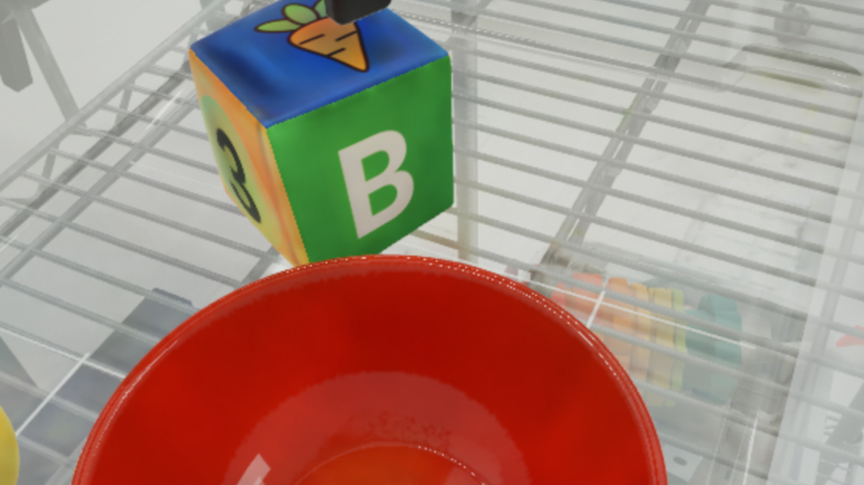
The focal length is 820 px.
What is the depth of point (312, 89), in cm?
28.6
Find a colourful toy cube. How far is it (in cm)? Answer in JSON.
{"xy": [376, 107], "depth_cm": 29.6}
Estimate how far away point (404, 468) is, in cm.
28.0
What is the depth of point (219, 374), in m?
0.261
